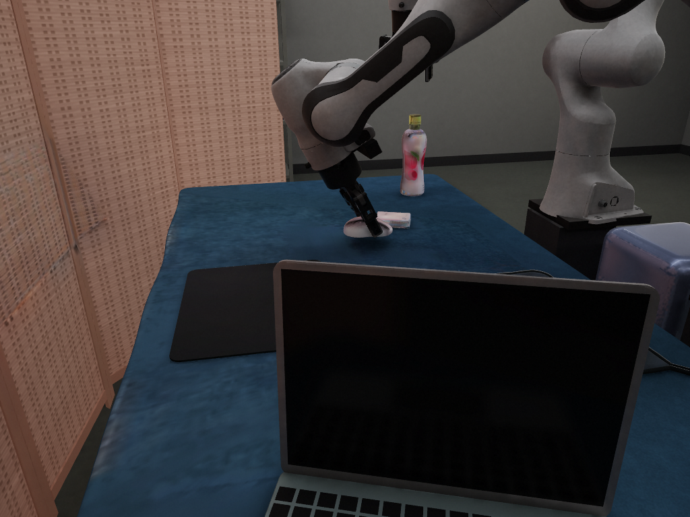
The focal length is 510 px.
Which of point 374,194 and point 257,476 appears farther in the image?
point 374,194

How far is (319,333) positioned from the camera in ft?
1.384

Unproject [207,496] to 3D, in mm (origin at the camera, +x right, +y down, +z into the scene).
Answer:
(-126, 219, 469)

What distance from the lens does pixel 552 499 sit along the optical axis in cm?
43.4

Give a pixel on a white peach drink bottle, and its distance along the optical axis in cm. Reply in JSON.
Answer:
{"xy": [416, 184], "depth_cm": 133.4}

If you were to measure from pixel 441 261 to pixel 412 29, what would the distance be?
422 millimetres

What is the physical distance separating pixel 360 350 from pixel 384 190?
1018 millimetres

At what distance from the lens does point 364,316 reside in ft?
1.343

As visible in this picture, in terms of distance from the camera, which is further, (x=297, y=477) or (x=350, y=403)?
(x=297, y=477)

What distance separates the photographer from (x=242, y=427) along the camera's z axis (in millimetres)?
552

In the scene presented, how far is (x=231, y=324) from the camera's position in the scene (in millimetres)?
743

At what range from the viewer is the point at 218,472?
19.48 inches

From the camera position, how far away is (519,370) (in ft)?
1.315

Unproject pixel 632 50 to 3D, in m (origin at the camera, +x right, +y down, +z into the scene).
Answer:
(0.535, -0.388, 0.950)

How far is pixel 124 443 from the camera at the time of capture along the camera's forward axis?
531 mm

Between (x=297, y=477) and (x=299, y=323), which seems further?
(x=297, y=477)

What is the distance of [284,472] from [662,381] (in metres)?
0.467

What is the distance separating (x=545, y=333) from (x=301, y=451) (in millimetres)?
239
